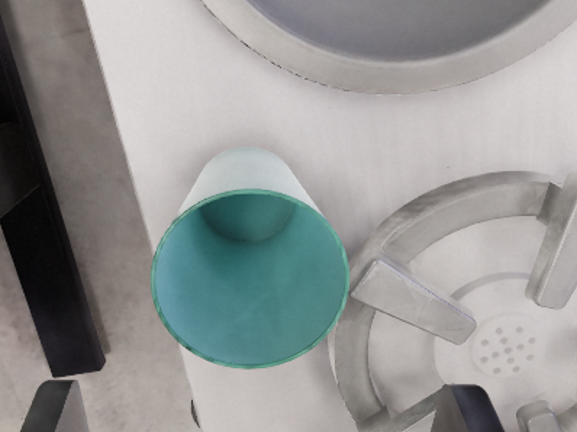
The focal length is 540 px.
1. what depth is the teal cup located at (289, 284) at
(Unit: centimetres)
16.4 centimetres.
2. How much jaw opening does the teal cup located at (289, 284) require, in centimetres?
4.9 centimetres.
